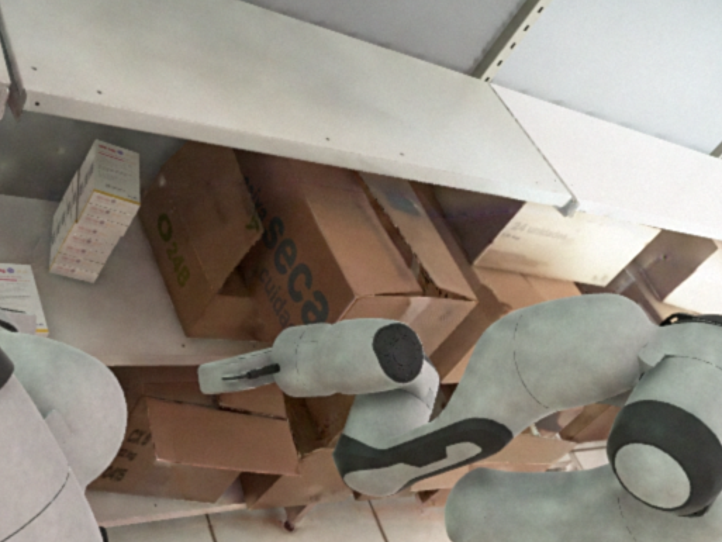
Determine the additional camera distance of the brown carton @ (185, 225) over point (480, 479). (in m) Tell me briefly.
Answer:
Measured from the camera, the brown carton @ (185, 225) sits behind point (480, 479) by 0.45 m.
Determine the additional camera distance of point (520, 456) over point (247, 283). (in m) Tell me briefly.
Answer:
Measured from the camera, point (520, 456) sits behind point (247, 283) by 0.61 m.
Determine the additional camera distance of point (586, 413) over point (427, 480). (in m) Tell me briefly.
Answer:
Measured from the camera, point (586, 413) sits behind point (427, 480) by 0.90 m.
